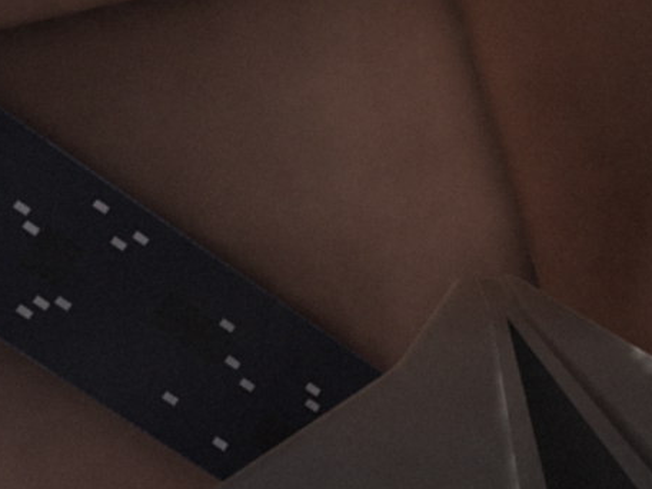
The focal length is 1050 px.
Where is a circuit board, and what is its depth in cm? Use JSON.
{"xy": [7, 263], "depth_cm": 11.2}
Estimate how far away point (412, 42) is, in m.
0.130
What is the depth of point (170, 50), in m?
0.121
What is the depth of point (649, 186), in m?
0.097
